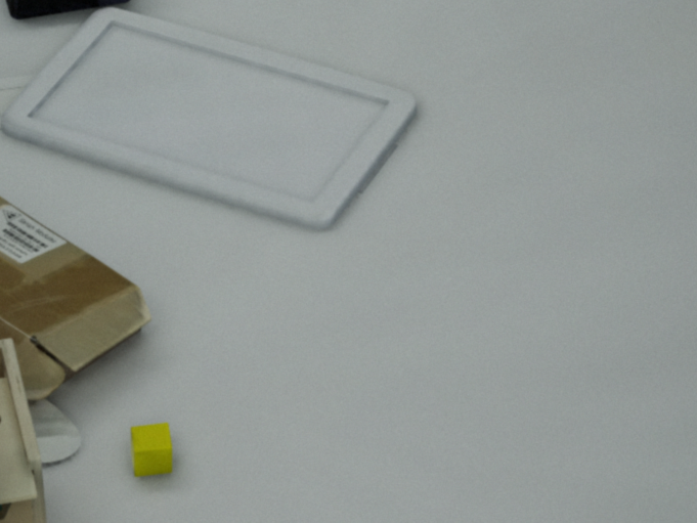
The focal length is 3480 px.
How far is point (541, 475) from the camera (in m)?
2.78
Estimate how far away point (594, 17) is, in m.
3.25
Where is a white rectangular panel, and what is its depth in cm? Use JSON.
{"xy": [161, 118], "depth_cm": 313.7}
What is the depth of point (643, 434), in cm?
281.4
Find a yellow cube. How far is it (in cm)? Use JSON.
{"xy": [155, 459], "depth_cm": 277.5}
